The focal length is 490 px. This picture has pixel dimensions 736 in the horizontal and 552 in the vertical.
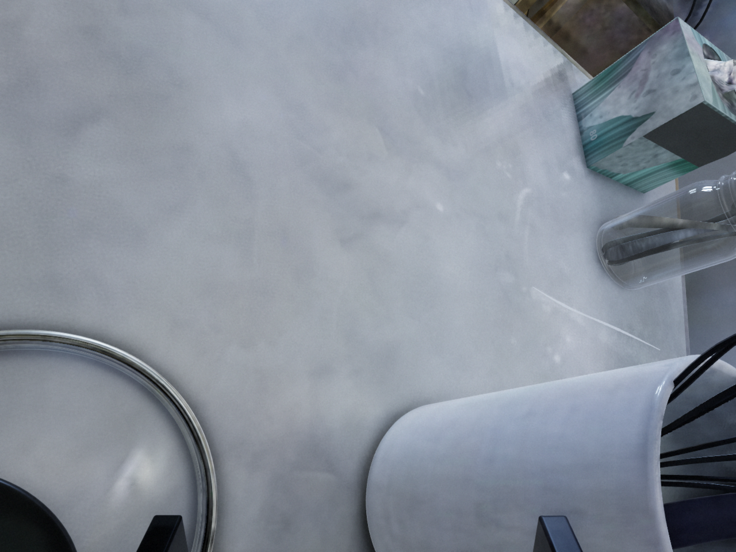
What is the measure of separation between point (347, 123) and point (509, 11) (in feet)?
1.102

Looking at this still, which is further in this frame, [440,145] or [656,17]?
[656,17]

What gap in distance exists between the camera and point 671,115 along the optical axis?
48.6 centimetres

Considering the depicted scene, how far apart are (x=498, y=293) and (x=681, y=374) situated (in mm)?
246

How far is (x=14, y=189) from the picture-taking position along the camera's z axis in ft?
0.827

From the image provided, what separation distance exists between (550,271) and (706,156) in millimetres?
251

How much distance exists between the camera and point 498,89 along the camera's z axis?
1.707 ft

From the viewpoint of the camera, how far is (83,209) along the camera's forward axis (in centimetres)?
26.7

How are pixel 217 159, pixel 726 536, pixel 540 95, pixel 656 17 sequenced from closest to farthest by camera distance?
pixel 726 536 < pixel 217 159 < pixel 540 95 < pixel 656 17

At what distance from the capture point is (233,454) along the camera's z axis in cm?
26.6

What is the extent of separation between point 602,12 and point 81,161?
3.706 ft

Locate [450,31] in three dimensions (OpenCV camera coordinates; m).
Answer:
(0.086, -0.254, 0.509)

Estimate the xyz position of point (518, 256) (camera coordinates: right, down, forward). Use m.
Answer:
(0.138, -0.018, 0.447)

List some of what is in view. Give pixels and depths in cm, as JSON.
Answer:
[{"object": "clear glass bottle", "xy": [693, 217], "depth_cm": 43.4}, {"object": "black wire whisk", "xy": [724, 344], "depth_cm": 15.8}]

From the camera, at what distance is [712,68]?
500 mm

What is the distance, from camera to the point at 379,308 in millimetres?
347

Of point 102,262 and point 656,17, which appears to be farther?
point 656,17

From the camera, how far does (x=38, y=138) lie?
0.873 ft
